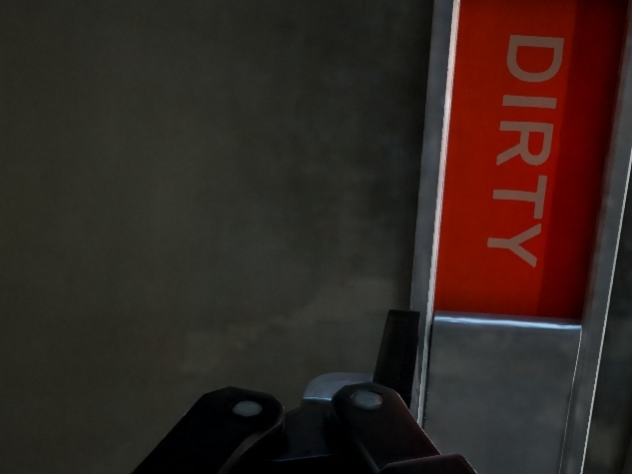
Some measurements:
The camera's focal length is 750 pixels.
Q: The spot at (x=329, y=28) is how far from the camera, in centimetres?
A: 17.7cm
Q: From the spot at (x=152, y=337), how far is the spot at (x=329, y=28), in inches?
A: 3.8in
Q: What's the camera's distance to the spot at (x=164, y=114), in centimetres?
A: 19.0cm
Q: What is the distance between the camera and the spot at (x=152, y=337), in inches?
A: 8.3in
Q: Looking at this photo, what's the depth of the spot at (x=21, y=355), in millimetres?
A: 217mm
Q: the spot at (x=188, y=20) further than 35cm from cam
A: No
